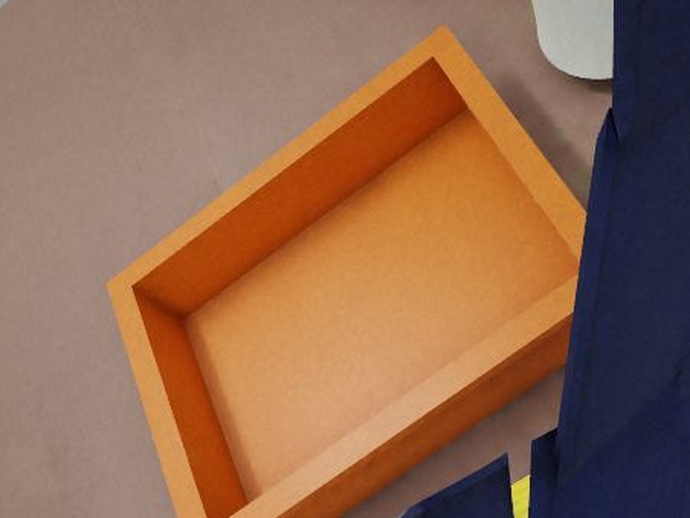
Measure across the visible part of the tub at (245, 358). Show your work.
Actual size ≈ 35.5 cm
Edges: (158, 453), (547, 161)
Size in pixels = √((547 − 158)² + (453 − 161)²) = 486 px
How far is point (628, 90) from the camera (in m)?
0.170
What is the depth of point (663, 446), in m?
0.255
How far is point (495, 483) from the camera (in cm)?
19.4
